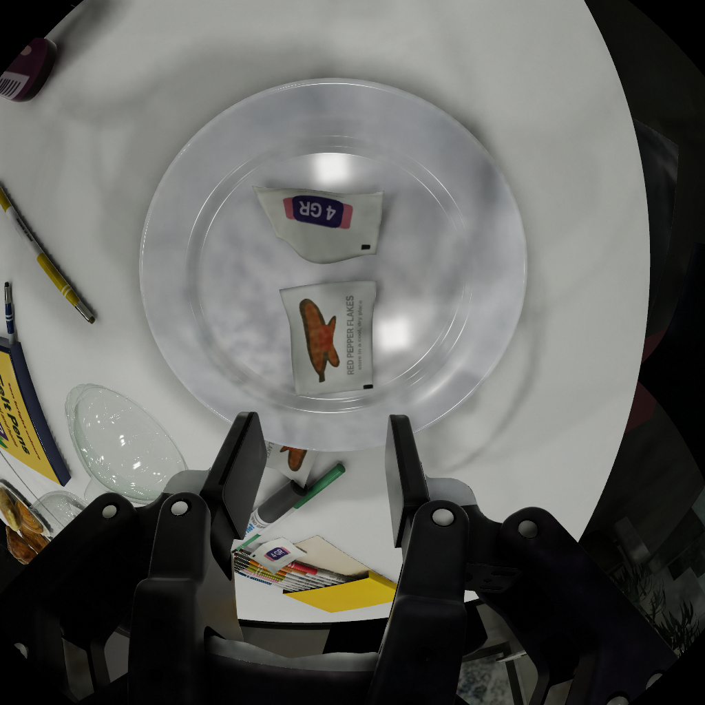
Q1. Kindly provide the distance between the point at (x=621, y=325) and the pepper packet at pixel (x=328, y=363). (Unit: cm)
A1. 18.9

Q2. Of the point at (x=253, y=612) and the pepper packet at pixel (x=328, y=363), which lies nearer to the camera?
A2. pepper packet at pixel (x=328, y=363)

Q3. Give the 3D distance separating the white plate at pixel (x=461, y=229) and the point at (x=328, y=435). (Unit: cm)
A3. 12.5

